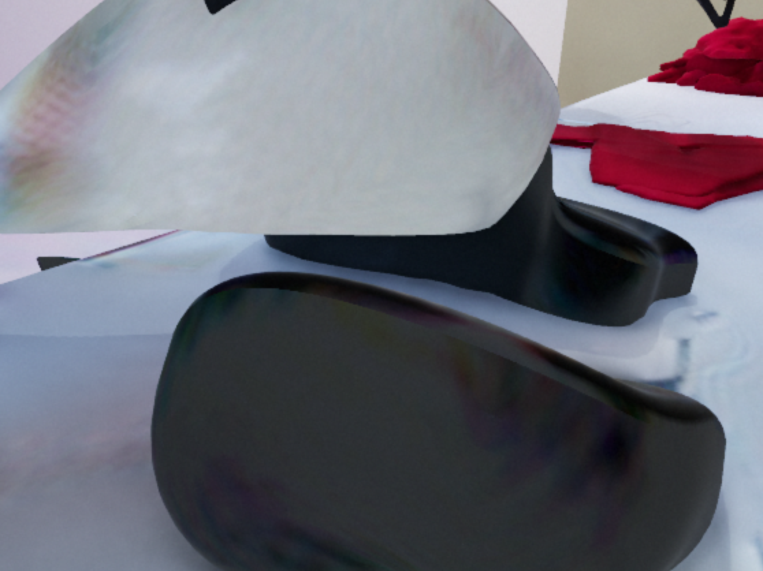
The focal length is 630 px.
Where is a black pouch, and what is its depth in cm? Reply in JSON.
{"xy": [514, 486], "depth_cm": 14.3}
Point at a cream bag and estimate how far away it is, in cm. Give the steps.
Position in the image: (373, 88)
Edge pixels: (8, 81), (553, 81)
Apparent span = 553 - 8 = 545 px
Actual span ≈ 24.1 cm
Depth = focal length * actual span / apparent span = 630 * 24.1 / 545 = 27.9 cm
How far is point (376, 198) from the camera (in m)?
0.286
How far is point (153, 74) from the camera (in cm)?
26.5
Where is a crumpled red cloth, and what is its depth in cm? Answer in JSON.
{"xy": [744, 74], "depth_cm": 128.0}
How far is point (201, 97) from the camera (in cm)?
26.4
